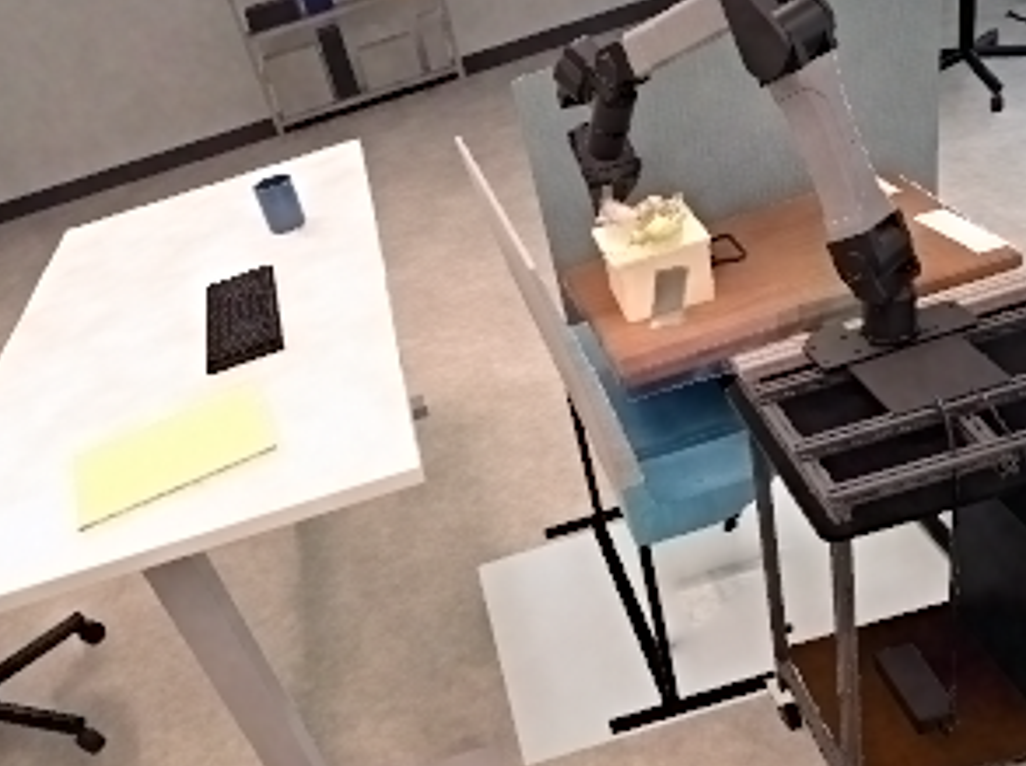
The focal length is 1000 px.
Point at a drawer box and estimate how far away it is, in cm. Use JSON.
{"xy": [670, 281], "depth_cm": 148.3}
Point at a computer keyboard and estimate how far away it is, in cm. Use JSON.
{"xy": [229, 341], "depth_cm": 164.6}
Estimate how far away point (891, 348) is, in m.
1.22
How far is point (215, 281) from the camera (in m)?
1.93
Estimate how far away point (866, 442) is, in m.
1.13
